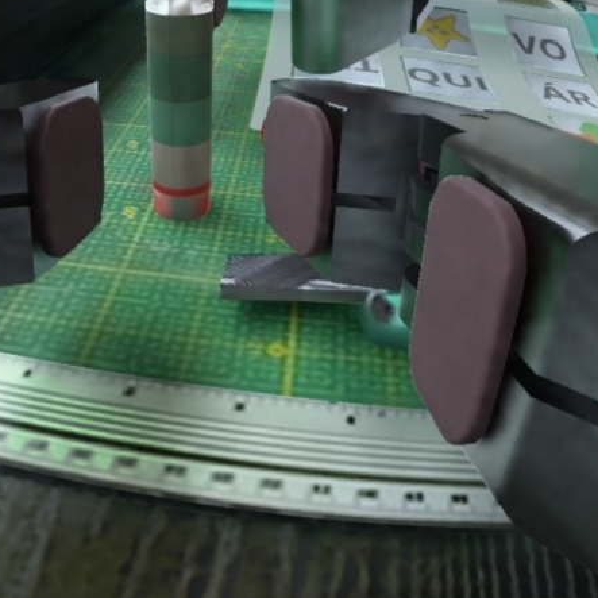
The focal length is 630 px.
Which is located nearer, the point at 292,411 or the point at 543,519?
the point at 543,519

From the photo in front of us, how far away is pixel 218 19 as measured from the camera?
0.225m

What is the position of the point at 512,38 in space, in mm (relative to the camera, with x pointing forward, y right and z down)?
(374, 145, -163)

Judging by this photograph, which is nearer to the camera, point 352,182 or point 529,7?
point 352,182

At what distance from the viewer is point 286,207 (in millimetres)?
129

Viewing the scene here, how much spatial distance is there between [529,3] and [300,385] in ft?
1.221

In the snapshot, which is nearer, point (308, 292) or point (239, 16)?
point (308, 292)

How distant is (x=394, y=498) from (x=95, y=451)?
0.063m

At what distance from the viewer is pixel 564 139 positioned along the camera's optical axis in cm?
8.6

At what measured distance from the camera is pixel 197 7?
0.518ft

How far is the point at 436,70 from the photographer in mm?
338

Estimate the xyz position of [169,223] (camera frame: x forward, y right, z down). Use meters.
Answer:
(0.199, -0.042, -0.024)

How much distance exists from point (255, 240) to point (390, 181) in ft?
0.301

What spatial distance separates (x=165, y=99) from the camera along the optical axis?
173 mm

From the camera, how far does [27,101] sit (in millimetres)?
101

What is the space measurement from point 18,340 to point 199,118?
0.083 meters

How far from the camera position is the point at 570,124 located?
0.995 ft
